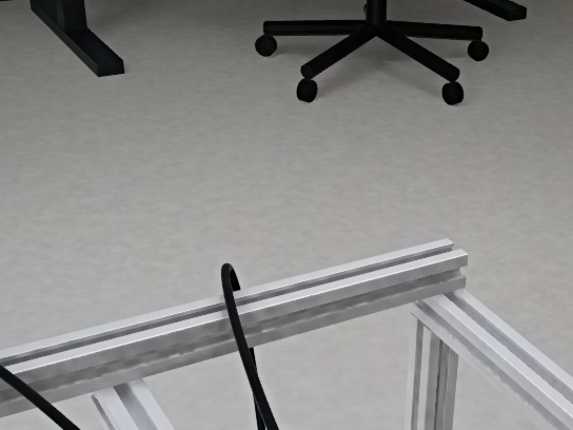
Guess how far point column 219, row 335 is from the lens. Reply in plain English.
In camera coordinates, point column 219, row 335 has a depth of 47.6cm.

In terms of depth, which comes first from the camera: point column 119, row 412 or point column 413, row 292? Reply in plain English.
Of point column 119, row 412 and point column 413, row 292, the lower depth value goes to point column 119, row 412.

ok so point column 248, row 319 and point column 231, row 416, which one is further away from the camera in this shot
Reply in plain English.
Comparing how far point column 248, row 319 and point column 231, row 416 are from the camera, the farther is point column 231, row 416.

